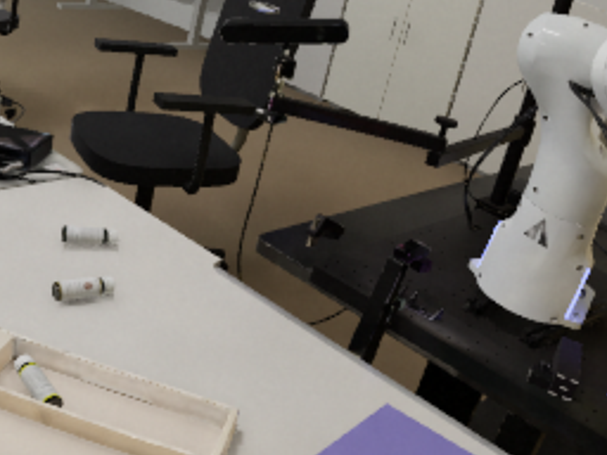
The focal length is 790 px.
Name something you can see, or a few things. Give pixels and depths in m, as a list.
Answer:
- light wooden tray (126, 425): 0.745 m

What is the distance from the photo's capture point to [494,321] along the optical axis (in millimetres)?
1066

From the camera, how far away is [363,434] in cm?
82.7

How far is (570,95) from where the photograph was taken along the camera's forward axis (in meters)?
0.92

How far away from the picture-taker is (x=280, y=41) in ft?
3.40

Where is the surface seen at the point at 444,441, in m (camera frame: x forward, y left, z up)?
(0.848, -0.159, -0.239)

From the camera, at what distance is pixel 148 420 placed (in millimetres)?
761

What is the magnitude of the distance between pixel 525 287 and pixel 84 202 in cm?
67.3

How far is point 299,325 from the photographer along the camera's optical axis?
3.330ft

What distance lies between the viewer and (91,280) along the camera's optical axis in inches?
37.02

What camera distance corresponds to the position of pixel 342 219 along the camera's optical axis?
1303 mm

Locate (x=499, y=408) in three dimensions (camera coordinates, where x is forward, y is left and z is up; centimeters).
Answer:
(191.4, -49.8, -45.5)
